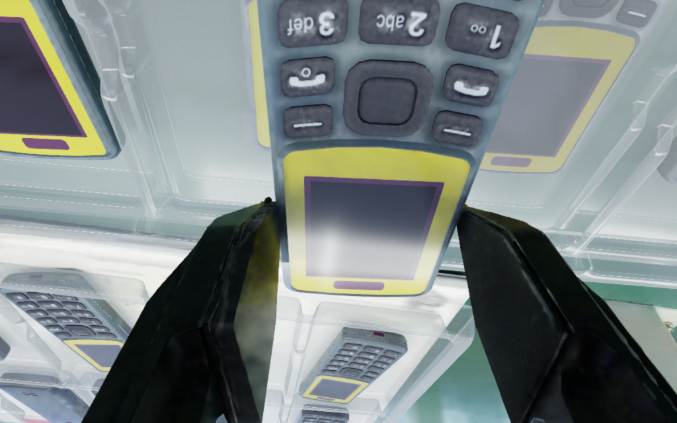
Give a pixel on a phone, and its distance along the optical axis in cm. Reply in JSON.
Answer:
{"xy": [345, 369], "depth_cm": 27.6}

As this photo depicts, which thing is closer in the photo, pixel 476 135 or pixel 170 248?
pixel 476 135

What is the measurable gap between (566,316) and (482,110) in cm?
4.1

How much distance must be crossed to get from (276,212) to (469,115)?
0.052m

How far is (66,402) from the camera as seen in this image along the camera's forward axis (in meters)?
0.359

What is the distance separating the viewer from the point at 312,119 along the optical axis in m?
0.076

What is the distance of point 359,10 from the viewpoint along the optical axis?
62 millimetres

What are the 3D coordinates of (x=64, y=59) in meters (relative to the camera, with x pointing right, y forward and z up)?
(-0.081, 0.111, 0.045)

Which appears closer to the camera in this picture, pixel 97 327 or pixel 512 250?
pixel 512 250

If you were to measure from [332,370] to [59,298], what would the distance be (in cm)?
18.2

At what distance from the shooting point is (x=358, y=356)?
262 millimetres

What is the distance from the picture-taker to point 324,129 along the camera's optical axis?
0.254 feet

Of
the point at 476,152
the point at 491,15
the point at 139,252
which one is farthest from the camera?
the point at 139,252

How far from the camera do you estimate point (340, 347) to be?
0.252 metres

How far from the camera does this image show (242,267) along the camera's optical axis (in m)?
0.065

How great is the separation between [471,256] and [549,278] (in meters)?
0.029

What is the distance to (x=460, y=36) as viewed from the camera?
0.210 feet

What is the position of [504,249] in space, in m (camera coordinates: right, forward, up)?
(0.032, 0.074, -0.007)
